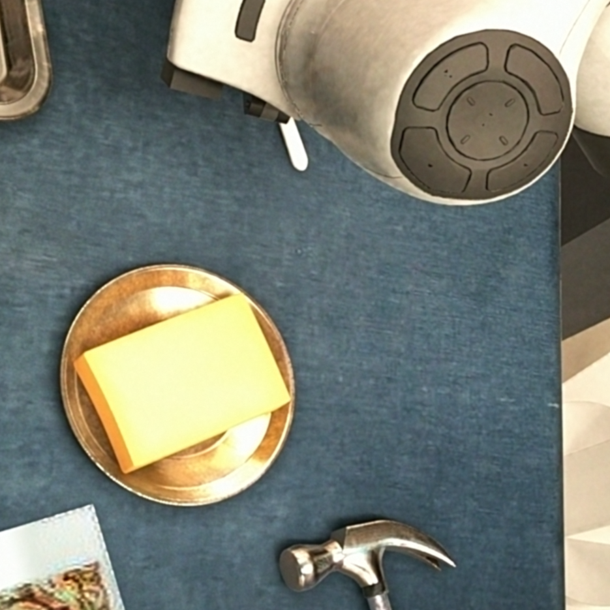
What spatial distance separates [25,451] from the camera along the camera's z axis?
76.9 cm

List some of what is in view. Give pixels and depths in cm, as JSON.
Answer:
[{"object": "white spoon", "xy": [294, 139], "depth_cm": 88.7}, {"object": "hammer", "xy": [360, 552], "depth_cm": 80.6}, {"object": "yellow sponge", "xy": [133, 393], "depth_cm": 76.8}]

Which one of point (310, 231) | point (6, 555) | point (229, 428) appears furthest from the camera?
point (310, 231)

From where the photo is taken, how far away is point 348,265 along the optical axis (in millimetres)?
882

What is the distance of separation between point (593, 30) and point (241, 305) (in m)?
0.30

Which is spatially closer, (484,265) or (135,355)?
(135,355)

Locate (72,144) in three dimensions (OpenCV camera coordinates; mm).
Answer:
(-136, -94, 832)

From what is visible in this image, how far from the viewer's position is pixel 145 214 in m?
0.84

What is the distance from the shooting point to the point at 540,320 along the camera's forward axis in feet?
3.04

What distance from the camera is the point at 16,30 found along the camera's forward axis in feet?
2.72

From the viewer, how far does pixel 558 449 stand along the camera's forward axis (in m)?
0.91

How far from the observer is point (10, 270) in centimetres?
79.5

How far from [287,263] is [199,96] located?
0.12 m

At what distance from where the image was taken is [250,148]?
2.884 ft

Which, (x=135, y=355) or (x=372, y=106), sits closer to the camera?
(x=372, y=106)

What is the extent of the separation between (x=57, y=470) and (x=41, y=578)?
5.9 centimetres

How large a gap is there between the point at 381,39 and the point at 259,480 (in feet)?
1.12

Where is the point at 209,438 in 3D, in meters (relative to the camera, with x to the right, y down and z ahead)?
(-0.054, 0.076, 0.811)
